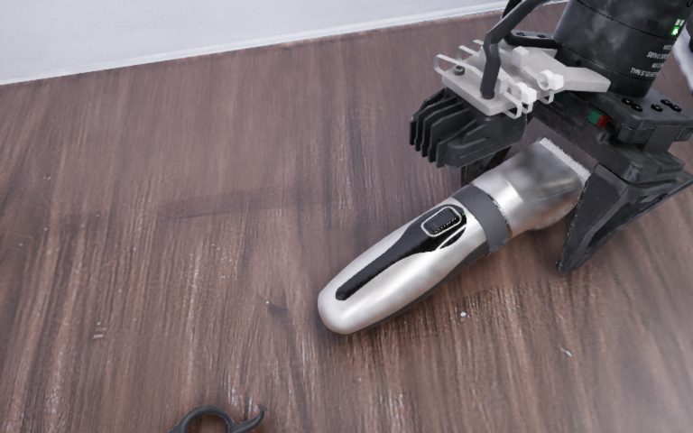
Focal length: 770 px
- what depth is the point at (504, 352) at
- Estimated at 41 centimetres.
- What depth does the camera see the black handled scissors near (202, 409) at?
- Its depth is about 41 centimetres.
- Quick one: depth of the point at (60, 379)?
- I'd estimate 44 centimetres.
- In this picture, how far from the camera is the point at (484, 322)?
- It's roughly 43 centimetres from the lens.
- How far back from the lens is the point at (149, 200)?
- Maybe 52 centimetres.
- Estimate how far from the lens the point at (366, 282) is.
- The depth is 41 centimetres.
- The point at (116, 72) is how far from the camera?
- That's 61 centimetres.
- Work out how far the point at (602, 344) is from the camera's viewpoint.
- I'd estimate 41 centimetres.
